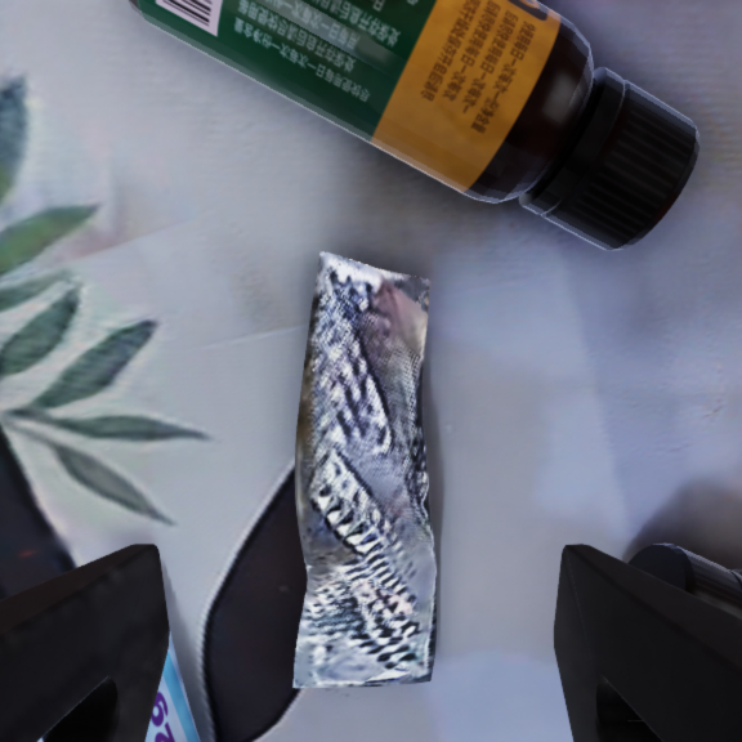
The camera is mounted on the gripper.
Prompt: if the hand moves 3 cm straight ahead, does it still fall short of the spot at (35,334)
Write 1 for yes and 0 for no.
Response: 1

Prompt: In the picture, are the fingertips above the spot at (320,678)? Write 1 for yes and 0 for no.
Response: 1

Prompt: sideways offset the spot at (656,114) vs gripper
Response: right 3.7 cm

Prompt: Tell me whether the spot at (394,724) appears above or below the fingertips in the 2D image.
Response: below

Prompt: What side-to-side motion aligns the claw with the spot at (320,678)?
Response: left 1.0 cm

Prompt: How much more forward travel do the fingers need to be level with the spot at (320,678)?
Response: about 3.7 cm

